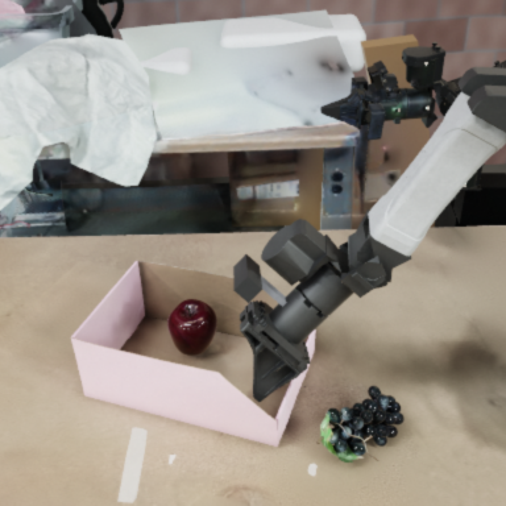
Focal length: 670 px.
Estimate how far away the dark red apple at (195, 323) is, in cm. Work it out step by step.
Real size ~ 8.6 cm
Opposite edges: (174, 345), (212, 307)
Size in the image = sqrt((212 - 174)**2 + (345 - 307)**2) = 54 px
Distance from the camera = focal length * real size / size in the image = 670 * 8.6 / 54 = 106.7 cm
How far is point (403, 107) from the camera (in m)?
1.28
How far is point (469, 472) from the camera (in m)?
0.86
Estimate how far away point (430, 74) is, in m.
1.24
